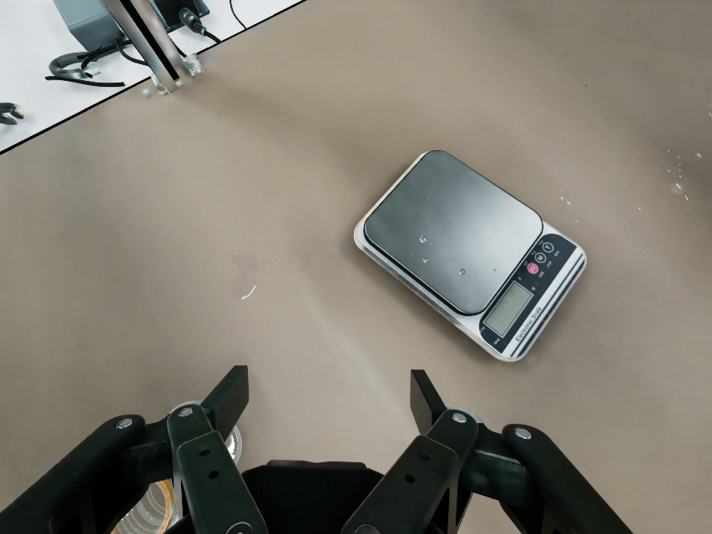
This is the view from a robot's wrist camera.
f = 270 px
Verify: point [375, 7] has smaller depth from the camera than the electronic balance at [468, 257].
no

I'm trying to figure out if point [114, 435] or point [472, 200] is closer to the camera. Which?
point [114, 435]

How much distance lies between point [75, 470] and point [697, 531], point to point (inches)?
17.6 inches

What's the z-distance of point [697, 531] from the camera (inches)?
10.0 inches

